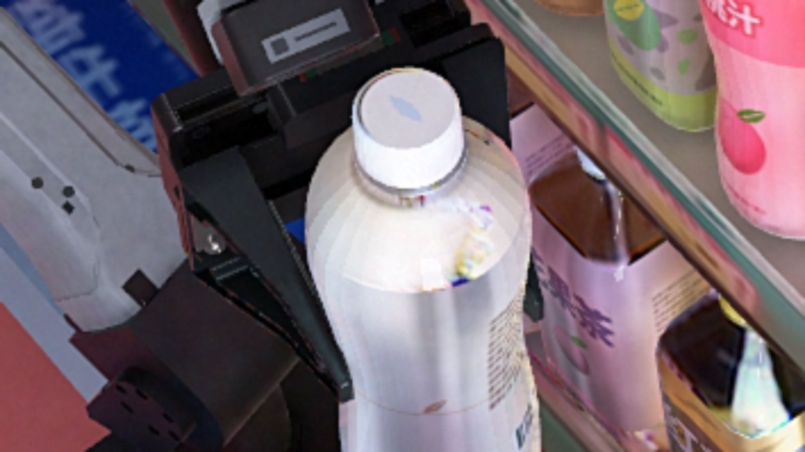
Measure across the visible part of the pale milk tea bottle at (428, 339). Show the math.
Physical size ≈ 5.5 cm
Opposite edges: (341, 348), (522, 330)
Size in the image = √((522 - 341)² + (348 - 330)²) = 182 px
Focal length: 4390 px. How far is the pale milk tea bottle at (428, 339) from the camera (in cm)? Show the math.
Depth = focal length × physical size / size in the image = 4390 × 5.5 / 182 = 132.7 cm
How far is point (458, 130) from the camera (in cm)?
124.5
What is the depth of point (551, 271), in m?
1.954
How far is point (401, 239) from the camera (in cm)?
125.6
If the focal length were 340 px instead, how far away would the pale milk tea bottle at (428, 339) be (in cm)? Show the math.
Depth = focal length × physical size / size in the image = 340 × 5.5 / 182 = 10.3 cm
